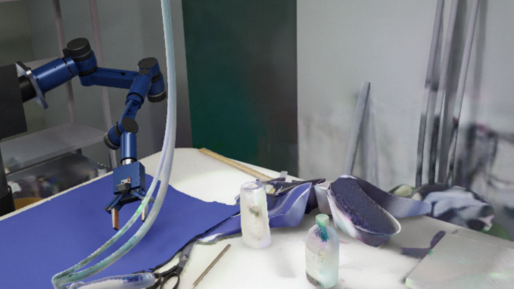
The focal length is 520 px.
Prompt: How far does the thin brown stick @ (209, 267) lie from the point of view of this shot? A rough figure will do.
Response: about 4 feet

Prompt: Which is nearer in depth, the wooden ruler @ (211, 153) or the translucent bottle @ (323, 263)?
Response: the translucent bottle

